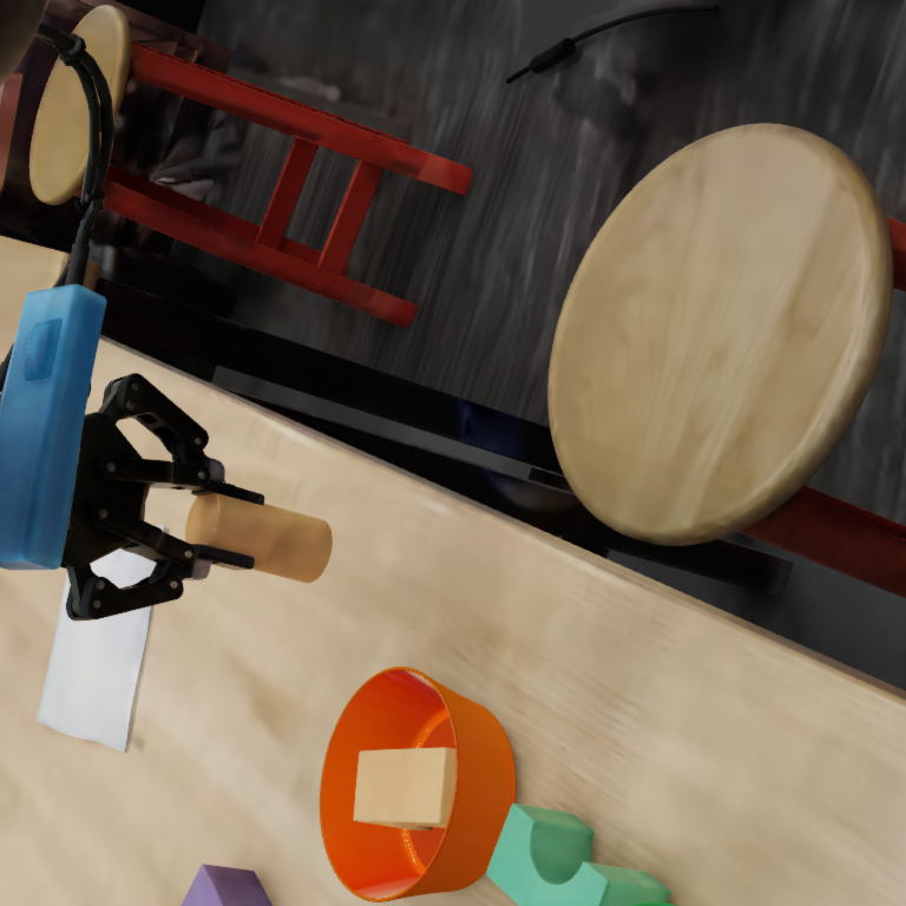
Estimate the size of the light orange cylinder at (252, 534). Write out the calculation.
Physical size ~ 8.4 cm
Edges: (187, 518), (330, 554)
Apparent size = sqrt((330 - 187)**2 + (554 - 518)**2) = 147 px
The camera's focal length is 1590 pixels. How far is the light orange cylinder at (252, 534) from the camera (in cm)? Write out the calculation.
Distance from the camera = focal length * physical size / apparent size = 1590 * 8.4 / 147 = 90.9 cm
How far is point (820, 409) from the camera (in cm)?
110.1
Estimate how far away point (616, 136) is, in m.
2.500
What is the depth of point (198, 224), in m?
2.661
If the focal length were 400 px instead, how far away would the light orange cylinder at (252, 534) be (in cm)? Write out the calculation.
Distance from the camera = focal length * physical size / apparent size = 400 * 8.4 / 147 = 22.9 cm
